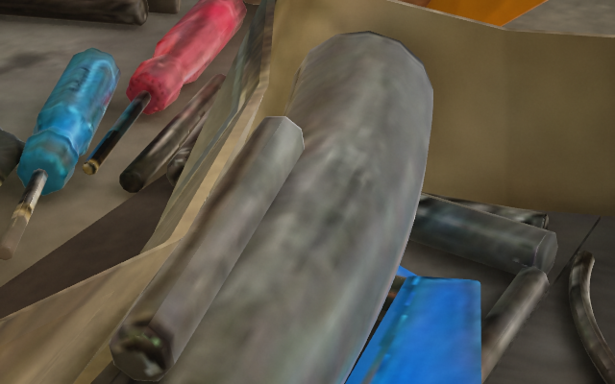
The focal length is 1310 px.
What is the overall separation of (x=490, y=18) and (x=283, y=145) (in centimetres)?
28.4

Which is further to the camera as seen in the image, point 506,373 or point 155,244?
point 506,373

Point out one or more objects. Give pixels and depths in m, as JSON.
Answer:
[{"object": "red handled screwdriver", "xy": [153, 95], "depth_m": 0.555}, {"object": "metal rod", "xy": [495, 325], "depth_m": 0.352}, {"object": "curved metal bar", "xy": [591, 340], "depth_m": 0.353}, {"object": "grey rod", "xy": [194, 277], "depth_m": 0.274}, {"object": "blue handled screwdriver", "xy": [73, 116], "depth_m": 0.513}]

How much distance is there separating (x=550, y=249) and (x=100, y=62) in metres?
0.25

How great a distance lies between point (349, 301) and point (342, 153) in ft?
0.17

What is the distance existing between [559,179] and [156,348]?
0.22 m

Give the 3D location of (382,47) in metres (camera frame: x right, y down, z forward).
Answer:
(0.023, -0.044, 0.404)

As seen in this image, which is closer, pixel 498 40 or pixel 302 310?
pixel 302 310

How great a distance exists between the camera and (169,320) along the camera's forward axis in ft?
0.86

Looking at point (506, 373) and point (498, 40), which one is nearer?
point (506, 373)

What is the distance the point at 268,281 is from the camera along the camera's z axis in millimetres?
293

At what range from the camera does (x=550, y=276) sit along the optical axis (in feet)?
1.30

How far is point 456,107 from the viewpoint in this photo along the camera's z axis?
0.44 metres

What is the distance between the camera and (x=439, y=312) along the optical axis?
34.6 centimetres

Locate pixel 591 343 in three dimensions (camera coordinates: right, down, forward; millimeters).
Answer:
(76, 41, 352)

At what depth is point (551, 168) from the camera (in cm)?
44.1

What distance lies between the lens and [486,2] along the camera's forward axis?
58.8cm

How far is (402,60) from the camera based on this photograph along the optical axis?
40.1 centimetres
